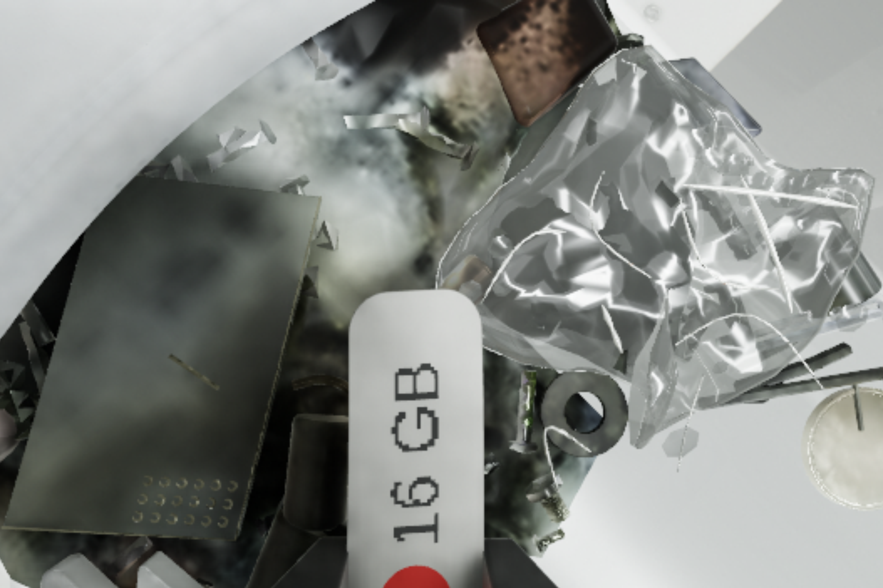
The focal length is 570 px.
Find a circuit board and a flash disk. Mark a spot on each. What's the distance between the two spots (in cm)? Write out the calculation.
Circuit board: pixel (129, 347), depth ≈ 8.1 cm
Flash disk: pixel (418, 377), depth ≈ 7.0 cm
Gap in the image plane ≈ 4.1 cm
Depth gap = 8.1 − 7.0 = 1.1 cm
Straight-line distance = √(gap in the image plane² + depth gap²) = √(4.1² + 1.1²) = 4.2 cm
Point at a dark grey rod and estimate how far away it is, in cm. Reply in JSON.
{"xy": [843, 352], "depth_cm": 10.1}
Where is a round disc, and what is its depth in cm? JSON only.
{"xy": [870, 476], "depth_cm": 10.0}
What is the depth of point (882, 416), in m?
0.100
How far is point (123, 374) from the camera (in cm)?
8.1
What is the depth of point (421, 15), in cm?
9.2
